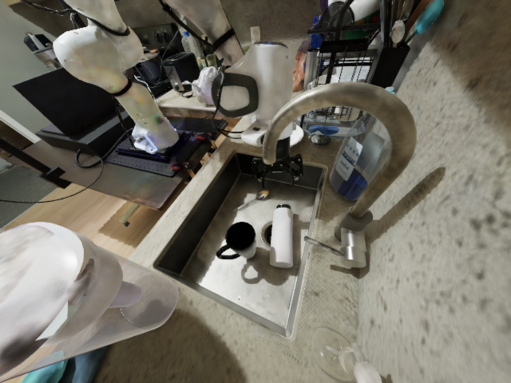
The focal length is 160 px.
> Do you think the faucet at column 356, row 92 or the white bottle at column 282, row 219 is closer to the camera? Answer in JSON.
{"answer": "faucet"}
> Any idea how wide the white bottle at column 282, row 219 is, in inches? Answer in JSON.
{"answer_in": 2.8}
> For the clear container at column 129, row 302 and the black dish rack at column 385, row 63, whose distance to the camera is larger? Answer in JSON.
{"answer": "black dish rack"}
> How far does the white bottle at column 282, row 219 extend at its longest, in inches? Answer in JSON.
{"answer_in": 8.8}
